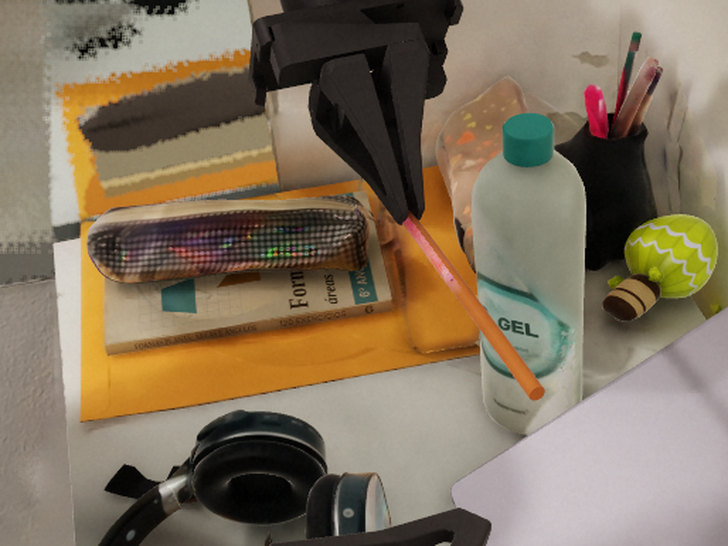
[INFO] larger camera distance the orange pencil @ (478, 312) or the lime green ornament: lime green ornament
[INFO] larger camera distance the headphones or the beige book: beige book
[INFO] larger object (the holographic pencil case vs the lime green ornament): holographic pencil case
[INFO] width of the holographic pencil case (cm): 5.3
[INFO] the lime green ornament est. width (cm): 5.6
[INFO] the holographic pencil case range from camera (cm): 93.8
